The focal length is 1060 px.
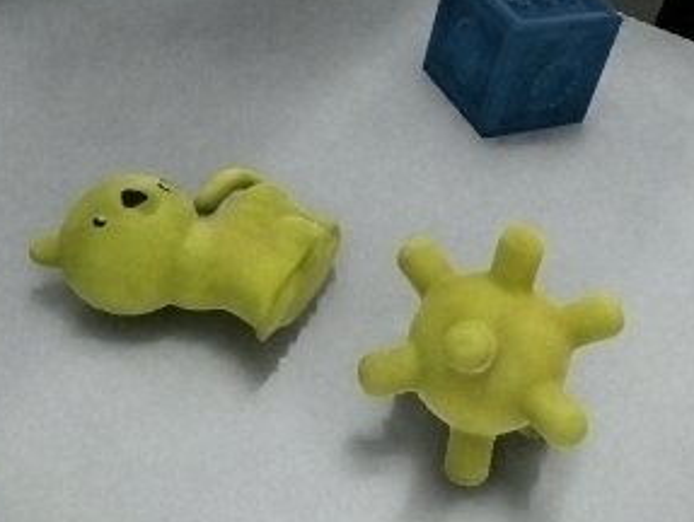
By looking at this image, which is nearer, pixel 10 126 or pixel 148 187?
pixel 148 187

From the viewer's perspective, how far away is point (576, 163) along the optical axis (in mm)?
442

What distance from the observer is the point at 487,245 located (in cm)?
39.4

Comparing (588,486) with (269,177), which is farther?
(269,177)

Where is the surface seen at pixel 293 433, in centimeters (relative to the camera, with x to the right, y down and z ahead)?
(-1.6, 5.2, 31.6)

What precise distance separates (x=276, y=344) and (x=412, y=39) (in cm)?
20.6

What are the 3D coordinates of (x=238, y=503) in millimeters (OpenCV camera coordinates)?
(-30, 68, 296)

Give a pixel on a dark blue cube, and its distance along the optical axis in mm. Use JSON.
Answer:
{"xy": [547, 54], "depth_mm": 425}

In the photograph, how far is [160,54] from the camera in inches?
17.63

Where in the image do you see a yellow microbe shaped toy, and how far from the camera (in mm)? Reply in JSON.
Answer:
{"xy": [460, 334], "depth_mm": 272}

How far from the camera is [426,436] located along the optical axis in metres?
0.324

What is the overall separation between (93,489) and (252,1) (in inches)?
10.78

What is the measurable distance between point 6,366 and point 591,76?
0.266 metres

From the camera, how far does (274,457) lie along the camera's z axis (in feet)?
1.014

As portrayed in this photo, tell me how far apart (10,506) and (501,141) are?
252mm

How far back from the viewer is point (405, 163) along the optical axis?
1.384ft

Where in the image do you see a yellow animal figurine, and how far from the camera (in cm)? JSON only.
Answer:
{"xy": [122, 230], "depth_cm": 31.3}

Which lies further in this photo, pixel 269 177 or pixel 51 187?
pixel 269 177

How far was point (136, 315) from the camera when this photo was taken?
0.340 metres

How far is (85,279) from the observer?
12.44 inches
